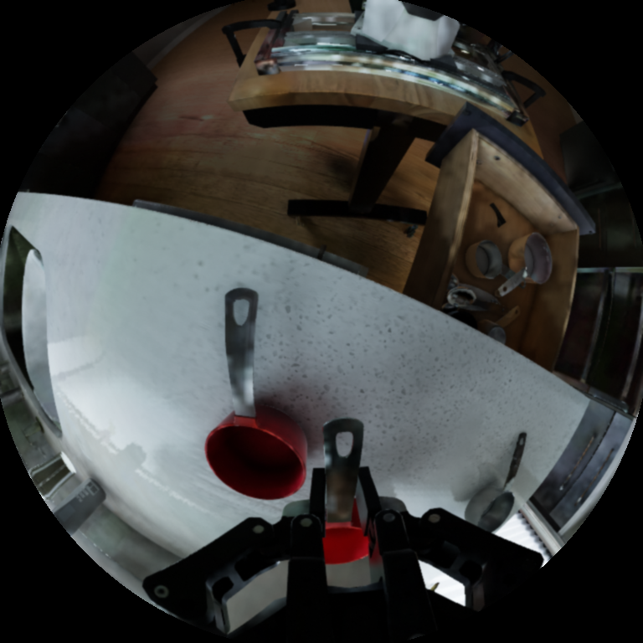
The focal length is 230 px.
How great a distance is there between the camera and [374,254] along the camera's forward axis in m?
1.020

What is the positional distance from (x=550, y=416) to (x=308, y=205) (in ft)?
3.291

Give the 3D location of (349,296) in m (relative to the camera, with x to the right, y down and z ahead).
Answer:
(0.018, -0.016, 0.147)

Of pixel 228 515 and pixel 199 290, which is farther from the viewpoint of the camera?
pixel 228 515

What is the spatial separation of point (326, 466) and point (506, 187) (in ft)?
1.438

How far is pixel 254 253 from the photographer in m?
0.145

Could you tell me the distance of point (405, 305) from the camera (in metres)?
0.147

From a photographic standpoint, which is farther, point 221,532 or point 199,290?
point 221,532

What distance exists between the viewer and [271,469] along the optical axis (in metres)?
0.161

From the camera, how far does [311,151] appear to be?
3.132ft

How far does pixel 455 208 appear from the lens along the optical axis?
20.7 centimetres

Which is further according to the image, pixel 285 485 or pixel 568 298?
pixel 568 298

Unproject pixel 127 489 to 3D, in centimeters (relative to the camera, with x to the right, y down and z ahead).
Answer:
(-30.6, 26.5, 19.3)

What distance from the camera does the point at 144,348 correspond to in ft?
0.517

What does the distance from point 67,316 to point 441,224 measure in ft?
1.611

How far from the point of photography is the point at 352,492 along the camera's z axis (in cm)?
10.0

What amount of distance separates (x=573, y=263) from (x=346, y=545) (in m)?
0.487
